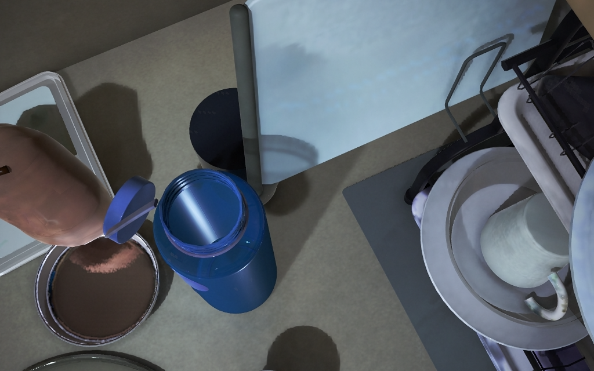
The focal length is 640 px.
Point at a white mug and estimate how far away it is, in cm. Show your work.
Position in the image: (517, 258)
Endpoints: (503, 209), (566, 311)
Size in pixels = √((566 - 503)² + (311 - 209)²) = 120 px
True size ≈ 11.0 cm
Distance from the camera = focal length × true size / size in pixels = 640 × 11.0 / 120 = 58.7 cm
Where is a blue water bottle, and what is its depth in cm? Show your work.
Position in the image: (200, 226)
Endpoints: (128, 179), (276, 274)
Size in pixels = √((276 - 128)² + (274 - 179)²) = 176 px
True size ≈ 17.6 cm
Distance from the camera = focal length × true size / size in pixels = 640 × 17.6 / 176 = 64.0 cm
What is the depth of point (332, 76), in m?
0.552
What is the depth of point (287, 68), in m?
0.523
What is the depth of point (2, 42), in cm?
73.9
